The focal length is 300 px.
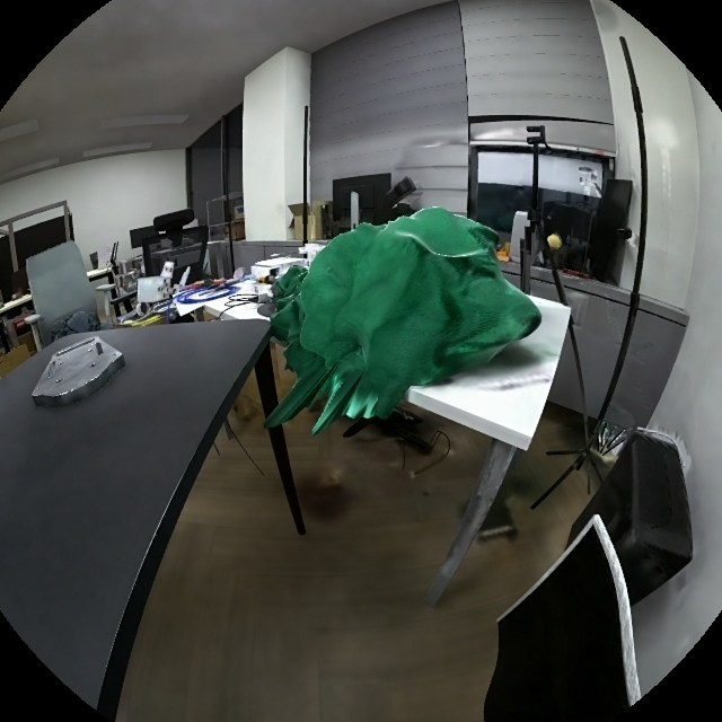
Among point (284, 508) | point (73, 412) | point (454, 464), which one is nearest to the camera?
point (73, 412)

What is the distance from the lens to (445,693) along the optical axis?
412mm

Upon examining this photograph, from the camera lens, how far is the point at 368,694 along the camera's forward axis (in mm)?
428

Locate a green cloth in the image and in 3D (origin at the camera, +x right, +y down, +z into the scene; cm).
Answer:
(344,318), at (-2.4, -6.2, 43.6)

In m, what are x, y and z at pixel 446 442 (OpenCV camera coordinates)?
(0.401, 0.385, 1.350)

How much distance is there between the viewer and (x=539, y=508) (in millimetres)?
953

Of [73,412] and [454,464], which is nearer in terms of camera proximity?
[73,412]

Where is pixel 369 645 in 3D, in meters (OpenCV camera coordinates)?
(0.023, 0.778, 0.566)

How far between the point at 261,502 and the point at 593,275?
1.777 meters

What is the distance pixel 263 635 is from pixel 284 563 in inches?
10.48

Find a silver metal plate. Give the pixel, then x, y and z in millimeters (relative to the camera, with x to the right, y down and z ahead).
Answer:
(78, 360), at (-517, -1, 382)

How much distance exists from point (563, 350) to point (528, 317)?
1.121 metres

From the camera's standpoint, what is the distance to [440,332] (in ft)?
1.384

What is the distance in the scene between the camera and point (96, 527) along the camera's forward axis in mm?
152

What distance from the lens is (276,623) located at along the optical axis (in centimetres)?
61.5

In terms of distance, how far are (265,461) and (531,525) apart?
44.37 inches

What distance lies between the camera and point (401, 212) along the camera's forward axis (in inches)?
62.90

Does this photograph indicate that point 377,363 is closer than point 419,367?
No

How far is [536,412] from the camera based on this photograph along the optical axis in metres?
0.343
